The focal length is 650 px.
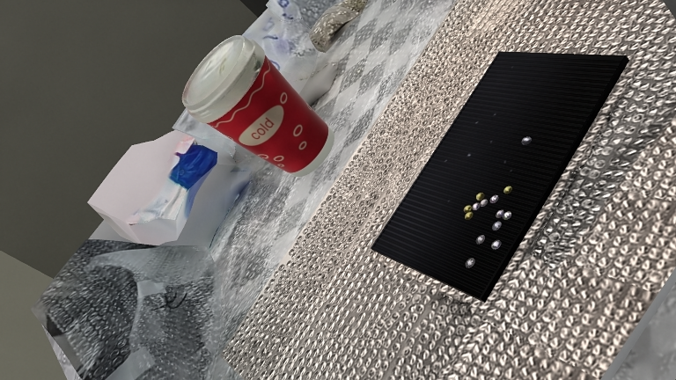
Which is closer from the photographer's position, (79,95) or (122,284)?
(122,284)

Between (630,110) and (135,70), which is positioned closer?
(630,110)

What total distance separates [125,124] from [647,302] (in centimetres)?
171.7

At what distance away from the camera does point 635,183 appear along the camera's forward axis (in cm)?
35.9

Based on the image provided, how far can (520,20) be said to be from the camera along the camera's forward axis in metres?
0.506

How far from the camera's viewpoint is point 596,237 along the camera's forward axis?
35.6 centimetres

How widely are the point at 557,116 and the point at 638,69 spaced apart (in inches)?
2.15

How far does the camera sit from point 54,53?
1.707 metres

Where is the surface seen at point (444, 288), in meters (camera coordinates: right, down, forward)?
(0.066, 0.061, 0.406)

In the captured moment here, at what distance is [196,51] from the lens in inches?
73.72

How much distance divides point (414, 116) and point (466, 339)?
213mm

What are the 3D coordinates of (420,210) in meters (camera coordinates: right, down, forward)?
(0.057, 0.014, 0.453)

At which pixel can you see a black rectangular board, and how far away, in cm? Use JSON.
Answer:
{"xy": [491, 163], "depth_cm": 43.2}

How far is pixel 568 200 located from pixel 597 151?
0.035m

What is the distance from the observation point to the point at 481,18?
54.5 cm

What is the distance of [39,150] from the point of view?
69.36 inches

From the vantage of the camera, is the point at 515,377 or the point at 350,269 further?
the point at 350,269

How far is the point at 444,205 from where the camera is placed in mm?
439
